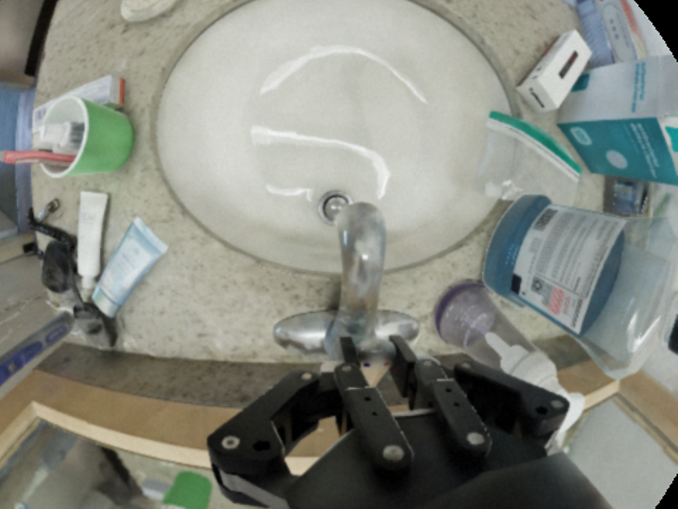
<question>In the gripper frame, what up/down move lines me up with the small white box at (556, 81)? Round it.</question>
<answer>Up by 0.25 m.</answer>
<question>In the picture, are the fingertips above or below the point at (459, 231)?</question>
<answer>Below.</answer>
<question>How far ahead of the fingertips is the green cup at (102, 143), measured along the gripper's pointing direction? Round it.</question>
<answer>About 0.05 m.</answer>
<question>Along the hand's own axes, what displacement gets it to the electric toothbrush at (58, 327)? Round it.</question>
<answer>Left by 0.35 m; down by 0.04 m; forward by 0.08 m.</answer>
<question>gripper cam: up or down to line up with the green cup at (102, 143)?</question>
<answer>Up.</answer>
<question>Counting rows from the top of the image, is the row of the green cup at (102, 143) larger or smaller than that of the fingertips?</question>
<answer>Smaller.</answer>
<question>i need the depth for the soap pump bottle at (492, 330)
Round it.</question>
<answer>About 0.22 m.</answer>
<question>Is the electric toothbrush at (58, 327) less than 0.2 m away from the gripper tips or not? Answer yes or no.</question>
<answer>No.</answer>
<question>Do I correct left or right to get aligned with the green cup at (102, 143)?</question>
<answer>Left.</answer>
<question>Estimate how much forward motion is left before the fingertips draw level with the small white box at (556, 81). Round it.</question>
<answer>About 0.06 m.</answer>
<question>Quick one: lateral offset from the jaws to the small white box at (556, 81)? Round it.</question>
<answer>Right by 0.24 m.</answer>
